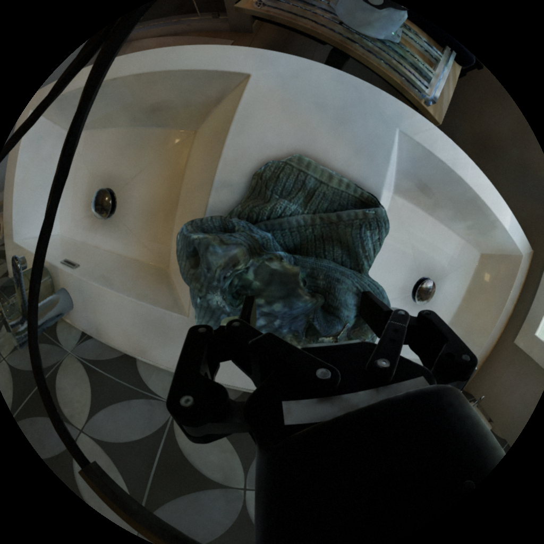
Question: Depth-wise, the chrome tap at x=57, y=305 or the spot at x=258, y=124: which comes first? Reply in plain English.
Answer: From the camera's viewpoint, the closer of the chrome tap at x=57, y=305 and the spot at x=258, y=124 is the spot at x=258, y=124.

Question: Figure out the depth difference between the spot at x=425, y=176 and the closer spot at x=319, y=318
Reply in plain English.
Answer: The difference in camera distance, the spot at x=425, y=176 minus the spot at x=319, y=318, is 2.7 in.

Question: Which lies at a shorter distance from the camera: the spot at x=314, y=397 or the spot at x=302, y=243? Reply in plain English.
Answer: Looking at the spot at x=314, y=397 and the spot at x=302, y=243, the camera sits closer to the spot at x=314, y=397.

